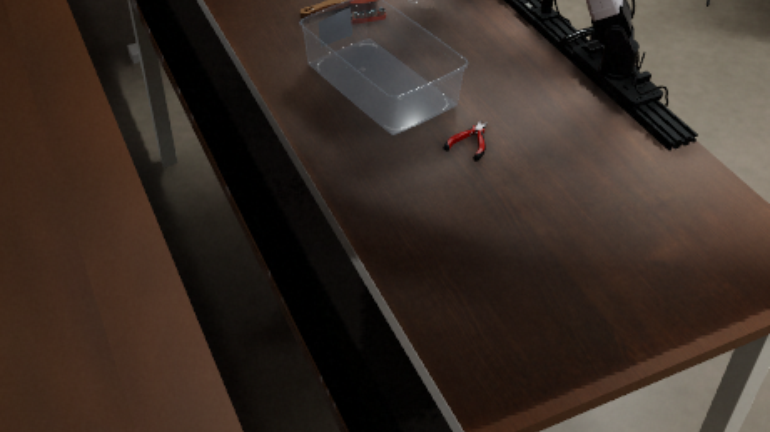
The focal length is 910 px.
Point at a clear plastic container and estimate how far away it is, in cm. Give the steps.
Location: (383, 70)
Edge pixels: (349, 98), (413, 21)
Apparent size = sqrt((413 - 349)**2 + (98 - 21)**2) = 100 px
True size ~ 20.1 cm
Distance = focal length * true size / apparent size = 910 * 20.1 / 100 = 182.9 cm
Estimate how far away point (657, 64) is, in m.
3.062
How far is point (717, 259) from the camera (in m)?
1.410
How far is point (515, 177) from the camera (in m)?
1.561
